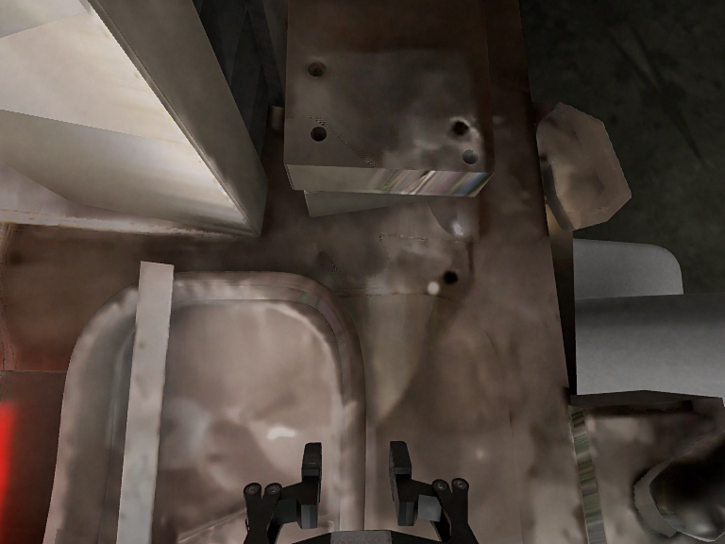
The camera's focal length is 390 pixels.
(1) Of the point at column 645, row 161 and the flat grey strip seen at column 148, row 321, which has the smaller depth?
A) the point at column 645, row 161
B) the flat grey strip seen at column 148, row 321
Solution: B
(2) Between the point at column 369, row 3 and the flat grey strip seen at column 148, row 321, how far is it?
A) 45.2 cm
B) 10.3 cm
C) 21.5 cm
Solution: C
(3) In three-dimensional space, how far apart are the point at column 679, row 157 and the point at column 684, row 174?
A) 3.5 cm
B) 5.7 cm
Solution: B
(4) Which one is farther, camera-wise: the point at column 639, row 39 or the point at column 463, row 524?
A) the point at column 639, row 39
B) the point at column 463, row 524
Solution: A
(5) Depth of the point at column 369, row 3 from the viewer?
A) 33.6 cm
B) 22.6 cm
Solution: B
